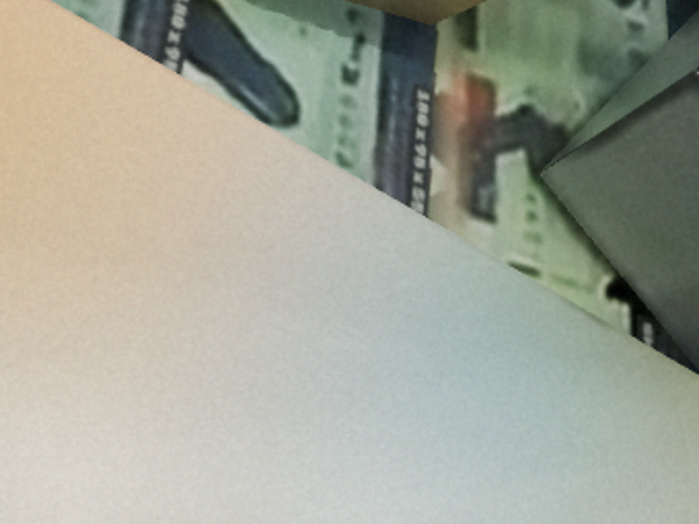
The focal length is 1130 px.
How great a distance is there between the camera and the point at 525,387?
27.0 centimetres

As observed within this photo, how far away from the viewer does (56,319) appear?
218 mm

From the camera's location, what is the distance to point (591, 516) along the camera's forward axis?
0.268 m

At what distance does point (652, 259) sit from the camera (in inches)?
15.36

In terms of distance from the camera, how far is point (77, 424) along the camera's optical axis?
21.4 cm

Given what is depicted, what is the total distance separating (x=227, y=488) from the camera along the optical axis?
226 millimetres

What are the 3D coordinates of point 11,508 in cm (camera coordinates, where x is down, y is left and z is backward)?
(4.4, 6.1, -20.4)

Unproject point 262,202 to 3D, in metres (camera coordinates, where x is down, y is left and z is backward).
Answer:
(-0.013, 0.019, -0.249)

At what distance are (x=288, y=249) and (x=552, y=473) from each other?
0.264 feet

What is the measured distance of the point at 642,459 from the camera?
0.920 feet

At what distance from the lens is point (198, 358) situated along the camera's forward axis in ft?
0.757

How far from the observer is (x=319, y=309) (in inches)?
9.78

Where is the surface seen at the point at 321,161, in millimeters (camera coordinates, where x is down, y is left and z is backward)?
(-23, 7, -262)

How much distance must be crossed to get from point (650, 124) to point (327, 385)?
16.5cm
